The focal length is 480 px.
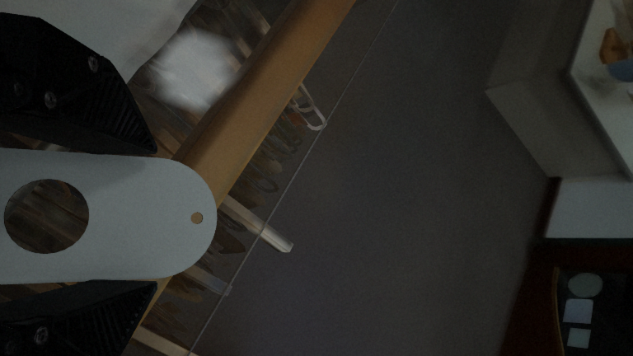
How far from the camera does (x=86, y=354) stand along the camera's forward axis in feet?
0.454

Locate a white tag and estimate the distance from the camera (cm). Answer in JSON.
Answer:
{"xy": [115, 189], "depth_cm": 19.2}

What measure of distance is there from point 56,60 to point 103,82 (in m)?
0.024

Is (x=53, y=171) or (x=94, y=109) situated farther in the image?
(x=53, y=171)

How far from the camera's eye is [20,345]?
0.368ft

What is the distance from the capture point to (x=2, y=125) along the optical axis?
0.444 feet

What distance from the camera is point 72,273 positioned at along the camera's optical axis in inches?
7.22

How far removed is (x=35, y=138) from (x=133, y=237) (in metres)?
0.056

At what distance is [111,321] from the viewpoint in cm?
15.3

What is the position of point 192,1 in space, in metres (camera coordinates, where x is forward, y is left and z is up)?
(0.281, 0.073, 0.104)

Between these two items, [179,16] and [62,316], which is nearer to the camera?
[62,316]

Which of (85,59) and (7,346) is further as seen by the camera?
(85,59)

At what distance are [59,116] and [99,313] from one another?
0.060 m

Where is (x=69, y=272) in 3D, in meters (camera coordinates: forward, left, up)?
(0.183, 0.095, -0.036)

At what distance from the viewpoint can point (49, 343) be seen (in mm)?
122

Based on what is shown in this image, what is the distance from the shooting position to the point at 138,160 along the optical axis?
0.646 feet

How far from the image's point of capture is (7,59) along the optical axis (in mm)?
109

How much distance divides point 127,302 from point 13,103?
78mm
